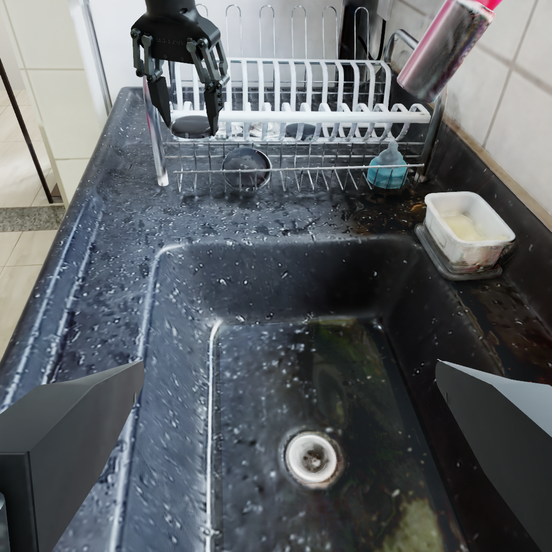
- how much to move the arm left or right and up or down so it lines up with the red flexible tap @ (467, 23)
In mm, please. Positive means left and down.
= [-87, -132]
- how much to move the arm left or right and up or down so it lines up with pixel (108, 540)
In mm, please. Count left and down as positive.
= [123, 188]
- how much to move the arm left or right and up or down so it lines up with pixel (441, 517)
In mm, please. Use signs: + is left and down.
= [-160, 257]
- how much to move the arm left or right and up or down so it lines up with pixel (456, 20)
In mm, please. Use signs: + is left and down.
= [-82, -134]
- How much farther forward along the approach axis is the red flexible tap @ (467, 23) than the fingertips (mm)?
= 95
- What is the depth gap between the gripper fingertips and pixel (108, 540), along the approach direction only (mm)?
= 150
